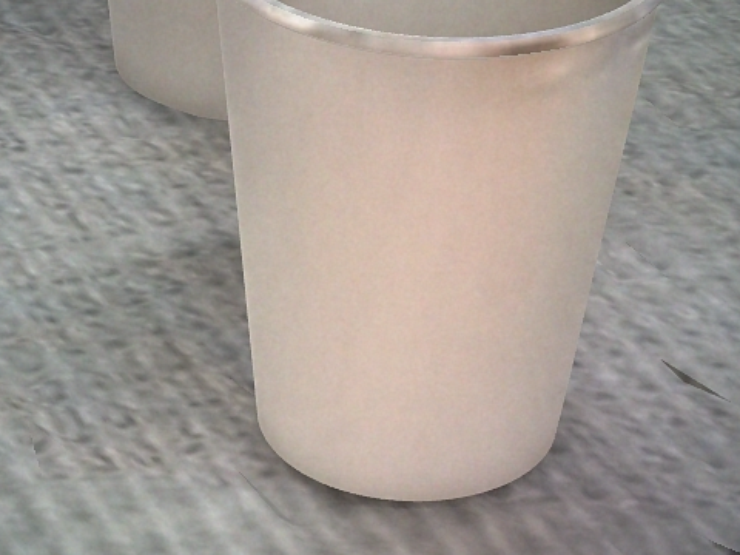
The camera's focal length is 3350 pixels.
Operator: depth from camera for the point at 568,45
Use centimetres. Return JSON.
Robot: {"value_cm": 48.8}
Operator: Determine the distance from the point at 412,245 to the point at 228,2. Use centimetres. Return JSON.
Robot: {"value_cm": 4.6}
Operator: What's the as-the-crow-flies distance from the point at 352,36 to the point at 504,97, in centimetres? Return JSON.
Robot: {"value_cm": 2.5}
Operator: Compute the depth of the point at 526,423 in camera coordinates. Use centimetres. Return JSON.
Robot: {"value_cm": 54.0}
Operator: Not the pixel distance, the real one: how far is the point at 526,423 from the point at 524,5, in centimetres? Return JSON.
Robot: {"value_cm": 6.9}
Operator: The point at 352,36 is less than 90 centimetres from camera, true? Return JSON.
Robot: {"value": true}
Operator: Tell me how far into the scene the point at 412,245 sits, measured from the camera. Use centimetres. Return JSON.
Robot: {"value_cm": 50.8}
